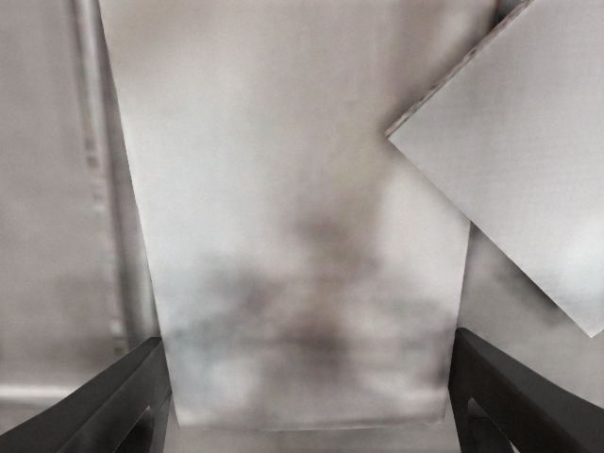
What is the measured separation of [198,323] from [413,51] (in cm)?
6.5

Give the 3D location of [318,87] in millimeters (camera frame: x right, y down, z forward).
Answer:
(3, -22, 86)

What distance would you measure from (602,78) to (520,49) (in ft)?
0.047

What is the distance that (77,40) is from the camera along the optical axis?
0.282 ft

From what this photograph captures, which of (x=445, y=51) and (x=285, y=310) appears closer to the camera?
(x=445, y=51)

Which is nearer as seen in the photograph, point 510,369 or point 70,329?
point 510,369

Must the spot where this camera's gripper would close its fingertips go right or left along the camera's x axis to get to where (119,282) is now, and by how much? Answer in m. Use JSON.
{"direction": "left", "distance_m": 0.038}

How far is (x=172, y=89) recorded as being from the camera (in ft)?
0.283

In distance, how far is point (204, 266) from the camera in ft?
0.334

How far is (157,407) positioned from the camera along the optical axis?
106 millimetres

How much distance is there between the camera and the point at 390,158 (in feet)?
0.301

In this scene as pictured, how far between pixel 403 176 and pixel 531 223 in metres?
0.024

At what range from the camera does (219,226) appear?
3.84 inches

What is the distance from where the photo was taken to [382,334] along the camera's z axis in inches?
4.30

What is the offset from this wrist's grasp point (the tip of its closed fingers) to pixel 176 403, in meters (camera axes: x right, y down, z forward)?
(-0.029, 0.011, 0.003)

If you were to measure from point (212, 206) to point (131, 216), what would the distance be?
0.055ft

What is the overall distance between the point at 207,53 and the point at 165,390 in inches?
2.71

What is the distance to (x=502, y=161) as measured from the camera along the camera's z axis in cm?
8.9

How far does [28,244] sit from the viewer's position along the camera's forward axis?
0.339ft

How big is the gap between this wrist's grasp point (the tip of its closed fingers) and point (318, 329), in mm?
11

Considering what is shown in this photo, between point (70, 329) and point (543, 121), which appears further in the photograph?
point (70, 329)

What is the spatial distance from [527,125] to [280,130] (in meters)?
0.040

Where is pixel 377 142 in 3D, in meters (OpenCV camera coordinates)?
(0.013, -0.014, 0.090)

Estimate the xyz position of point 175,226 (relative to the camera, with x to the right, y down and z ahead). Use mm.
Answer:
(-23, 0, 98)
